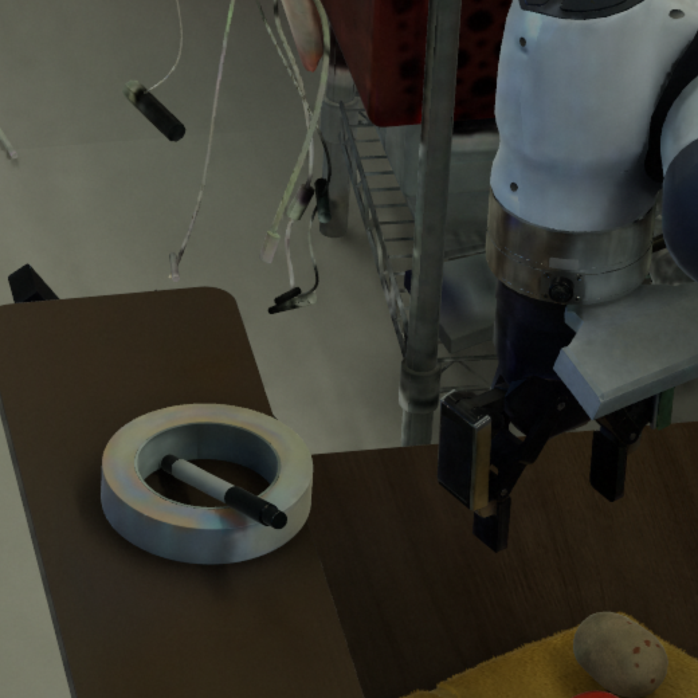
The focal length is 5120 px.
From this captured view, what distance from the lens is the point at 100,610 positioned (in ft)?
8.839

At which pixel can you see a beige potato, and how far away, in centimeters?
[618, 646], 279.9 centimeters

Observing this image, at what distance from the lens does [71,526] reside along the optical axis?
2.751m

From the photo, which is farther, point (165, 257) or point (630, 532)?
point (165, 257)

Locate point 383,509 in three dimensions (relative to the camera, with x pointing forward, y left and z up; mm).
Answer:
(2987, -20, -94)

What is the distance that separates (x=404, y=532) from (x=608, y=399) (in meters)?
0.368

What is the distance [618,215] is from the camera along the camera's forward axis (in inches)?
104.31

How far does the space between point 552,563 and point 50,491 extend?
334 mm

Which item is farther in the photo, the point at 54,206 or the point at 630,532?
the point at 54,206

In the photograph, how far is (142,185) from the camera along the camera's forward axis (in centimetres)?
454.9

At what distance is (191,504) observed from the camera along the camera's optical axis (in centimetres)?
277.1

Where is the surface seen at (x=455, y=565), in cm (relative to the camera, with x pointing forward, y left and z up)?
(294.7, -6.1, -12.5)

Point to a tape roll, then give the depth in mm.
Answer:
(179, 432), 2789 mm

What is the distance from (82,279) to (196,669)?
178.8 centimetres

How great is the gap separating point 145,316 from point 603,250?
0.356 metres

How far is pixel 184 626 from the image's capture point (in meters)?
2.686

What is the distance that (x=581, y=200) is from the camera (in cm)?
264.1

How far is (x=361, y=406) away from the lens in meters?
4.289
